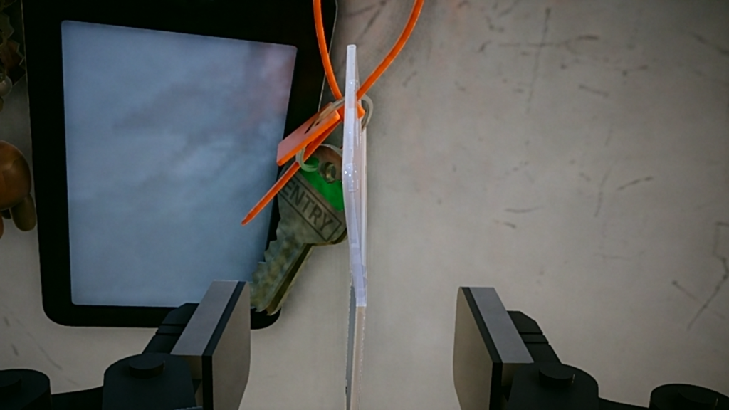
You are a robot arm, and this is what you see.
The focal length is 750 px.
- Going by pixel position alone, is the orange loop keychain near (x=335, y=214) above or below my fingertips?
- above
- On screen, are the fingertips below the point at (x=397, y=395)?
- no
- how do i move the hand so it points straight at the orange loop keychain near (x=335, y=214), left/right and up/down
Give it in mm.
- left by 4 mm / up by 17 mm
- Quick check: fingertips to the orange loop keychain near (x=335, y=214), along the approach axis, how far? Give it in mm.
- ~33 mm
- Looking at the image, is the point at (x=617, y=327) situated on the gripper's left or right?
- right
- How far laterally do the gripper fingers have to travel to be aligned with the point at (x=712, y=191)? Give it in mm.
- right by 93 mm
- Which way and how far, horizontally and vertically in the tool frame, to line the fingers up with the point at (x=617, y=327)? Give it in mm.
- right by 78 mm / down by 27 mm
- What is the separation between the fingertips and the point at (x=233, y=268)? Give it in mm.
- ~73 mm
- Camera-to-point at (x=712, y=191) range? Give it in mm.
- ~195 mm
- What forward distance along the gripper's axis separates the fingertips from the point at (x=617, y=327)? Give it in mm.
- ~67 mm
